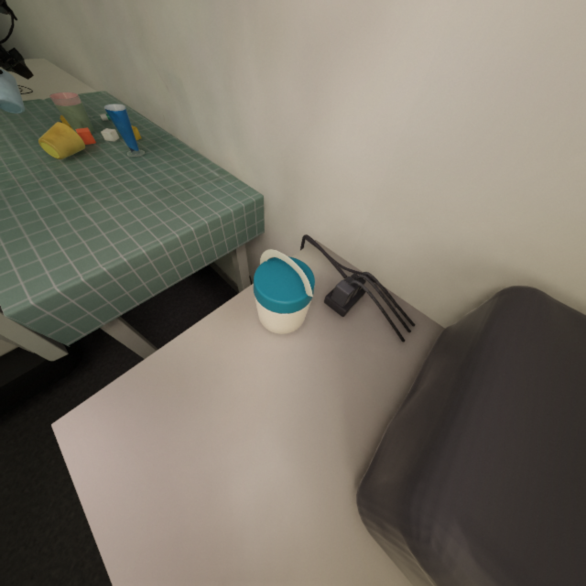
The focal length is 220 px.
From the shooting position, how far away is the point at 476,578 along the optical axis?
133 millimetres

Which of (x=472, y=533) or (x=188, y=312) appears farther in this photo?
(x=188, y=312)

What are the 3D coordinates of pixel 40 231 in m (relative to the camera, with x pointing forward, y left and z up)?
(0.482, 0.565, 0.139)

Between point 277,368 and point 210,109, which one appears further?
point 210,109

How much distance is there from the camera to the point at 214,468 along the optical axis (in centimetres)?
29.3

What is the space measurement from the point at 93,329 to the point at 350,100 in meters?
0.693

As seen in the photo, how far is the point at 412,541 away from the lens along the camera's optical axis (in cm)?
15.8

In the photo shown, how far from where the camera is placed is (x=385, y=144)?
345 millimetres

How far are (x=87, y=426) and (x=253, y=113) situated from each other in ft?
2.193

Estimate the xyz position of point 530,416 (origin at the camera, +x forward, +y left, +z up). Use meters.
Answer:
(0.186, -0.205, -0.106)

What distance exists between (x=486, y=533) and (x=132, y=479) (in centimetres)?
37.4

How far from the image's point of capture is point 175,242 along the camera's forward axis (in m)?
0.515

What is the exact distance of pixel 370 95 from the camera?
0.324 metres

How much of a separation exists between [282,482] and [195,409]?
0.161 m

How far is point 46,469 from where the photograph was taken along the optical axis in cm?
82.6

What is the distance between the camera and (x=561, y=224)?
10.26 inches

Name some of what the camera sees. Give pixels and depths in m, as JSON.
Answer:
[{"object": "white tub", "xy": [293, 298], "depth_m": 0.329}, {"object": "green cup", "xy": [78, 120], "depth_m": 0.734}, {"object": "pink cup", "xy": [67, 101], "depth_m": 0.691}, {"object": "blue cone", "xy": [122, 120], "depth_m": 0.633}, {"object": "yellow cup", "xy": [55, 145], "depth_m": 0.626}]

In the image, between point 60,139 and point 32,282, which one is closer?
point 32,282
